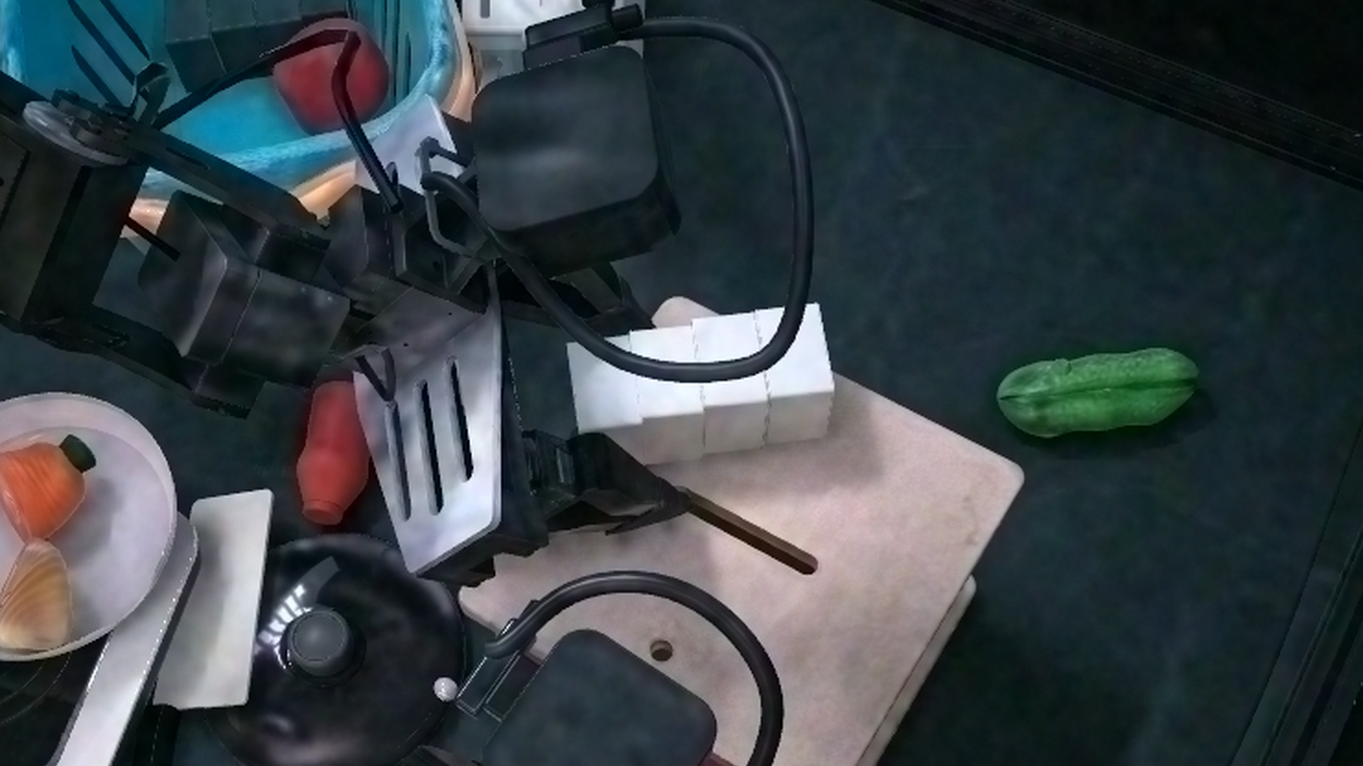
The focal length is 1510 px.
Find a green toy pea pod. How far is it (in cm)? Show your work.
Pixel: (1100, 396)
Edges: (999, 405), (1197, 380)
Span in pixels = sqrt((1197 - 999)^2 + (405 - 380)^2) = 200 px
Physical span ≈ 8.5 cm
Depth = focal length * physical span / span in pixels = 1510 * 8.5 / 200 = 64.2 cm
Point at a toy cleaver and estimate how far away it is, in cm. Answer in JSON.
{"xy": [201, 638], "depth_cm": 63.3}
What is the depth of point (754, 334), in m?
0.520
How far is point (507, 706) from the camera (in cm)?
38.0
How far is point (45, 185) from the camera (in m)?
0.364
